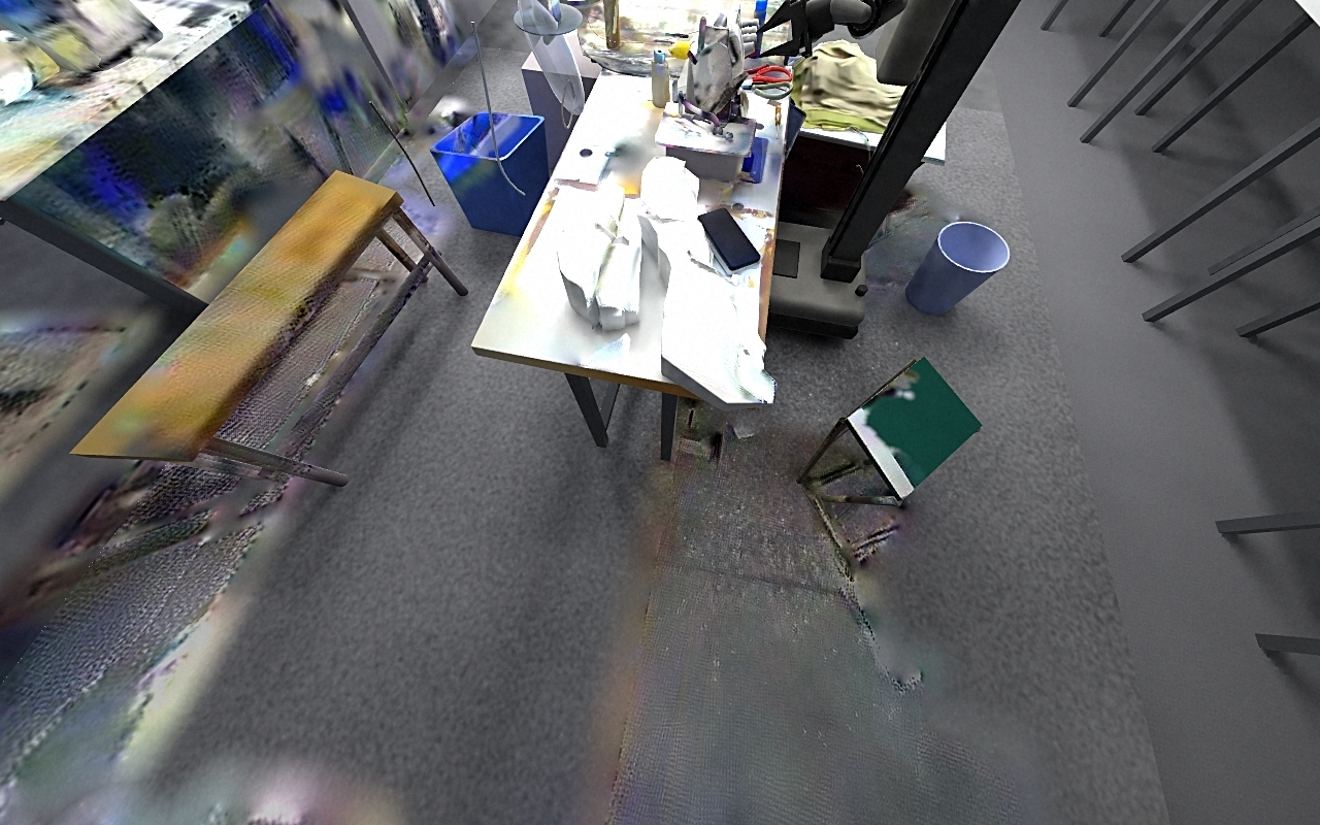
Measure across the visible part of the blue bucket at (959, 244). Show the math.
Real size ≈ 25.8 cm
Edges: (933, 242), (972, 291)
Size in pixels = √((972 − 933)² + (291 − 242)²) = 63 px
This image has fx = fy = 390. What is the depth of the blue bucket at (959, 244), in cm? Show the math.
Distance = focal length × real size ÷ size in pixels = 390 × 25.8 ÷ 63 = 159.7 cm
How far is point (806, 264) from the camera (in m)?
1.601
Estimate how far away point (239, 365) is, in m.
1.083
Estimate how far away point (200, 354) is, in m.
1.083
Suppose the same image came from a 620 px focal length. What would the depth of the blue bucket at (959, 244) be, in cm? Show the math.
Distance = focal length × real size ÷ size in pixels = 620 × 25.8 ÷ 63 = 253.9 cm
